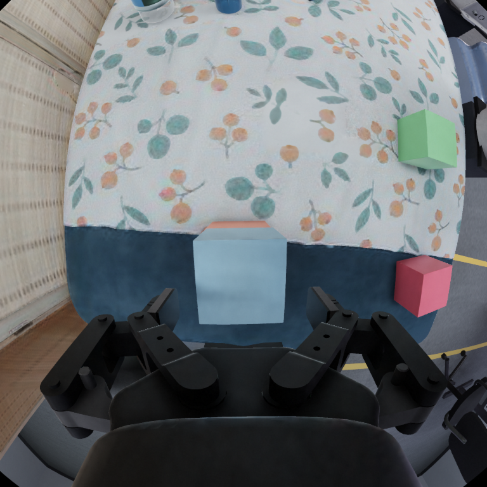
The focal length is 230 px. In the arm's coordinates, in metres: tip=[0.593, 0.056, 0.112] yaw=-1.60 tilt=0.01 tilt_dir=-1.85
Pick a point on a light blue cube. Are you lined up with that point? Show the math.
Light blue cube: at (242, 287)
Where the gripper would land: (242, 286)
Gap right in the picture ≈ 0.000 m
Gap up in the picture ≈ -0.001 m
Picture right, in the arm's axes = (cos(yaw), sin(yaw)) = (cos(-1.60), sin(-1.60)) = (-0.029, -1.000)
Picture up, in the arm's axes = (-sin(yaw), cos(yaw)) = (1.000, -0.029)
Move = gap right × picture right + gap up × picture up = 0.000 × (-0.029, -1.000) + (-0.001) × (1.000, -0.029) = (-0.001, 0.000) m
Target = tip + move = (0.593, 0.056) + (-0.001, 0.000) = (0.592, 0.056) m
Length of the move = √((-0.001)² + 0.000²) = 0.001 m
Lined up (within 0.02 m)? 0.001 < 0.02, so yes
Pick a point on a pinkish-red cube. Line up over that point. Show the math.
Pinkish-red cube: at (427, 282)
Where the gripper would land: (242, 286)
Gap right in the picture ≈ 0.264 m
Gap up in the picture ≈ -0.039 m
Picture right, in the arm's axes = (cos(yaw), sin(yaw)) = (cos(-1.60), sin(-1.60)) = (-0.029, -1.000)
Picture up, in the arm's axes = (-sin(yaw), cos(yaw)) = (1.000, -0.029)
Move = gap right × picture right + gap up × picture up = 0.264 × (-0.029, -1.000) + (-0.039) × (1.000, -0.029) = (-0.047, -0.263) m
Target = tip + move = (0.593, 0.056) + (-0.047, -0.263) = (0.546, -0.207) m
Length of the move = √((-0.047)² + (-0.263)²) = 0.267 m
Lined up before the move (within 0.02 m)? 0.267 ≥ 0.02, so no
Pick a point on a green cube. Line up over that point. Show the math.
Green cube: at (436, 136)
Where the gripper would land: (242, 286)
Gap right in the picture ≈ 0.265 m
Gap up in the picture ≈ 0.166 m
Picture right, in the arm's axes = (cos(yaw), sin(yaw)) = (cos(-1.60), sin(-1.60)) = (-0.029, -1.000)
Picture up, in the arm's axes = (-sin(yaw), cos(yaw)) = (1.000, -0.029)
Move = gap right × picture right + gap up × picture up = 0.265 × (-0.029, -1.000) + 0.166 × (1.000, -0.029) = (0.158, -0.270) m
Target = tip + move = (0.593, 0.056) + (0.158, -0.270) = (0.751, -0.214) m
Length of the move = √(0.158² + (-0.270)²) = 0.313 m
Lined up before the move (within 0.02 m)? 0.313 ≥ 0.02, so no
